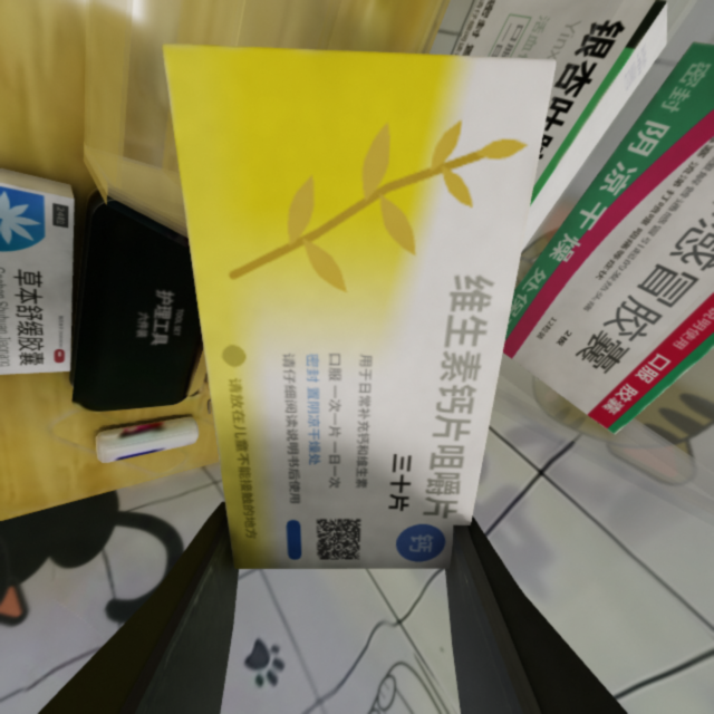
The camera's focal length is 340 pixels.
In this image, the white small bottle at (131, 443) is behind the surface at (106, 398) by roughly 5.0cm.
The estimated depth of the surface at (223, 393) from the camera is 7.3cm.
The actual distance between the white small bottle at (131, 443) and the surface at (12, 87) is close to 27.0cm.
Between the surface at (502, 266) and the surface at (154, 433), the object deeper in the scene is the surface at (154, 433).
Of the surface at (80, 86) and the surface at (57, 346), the camera is farther from the surface at (57, 346).
From the lens, the surface at (12, 87) is about 17.1cm away.
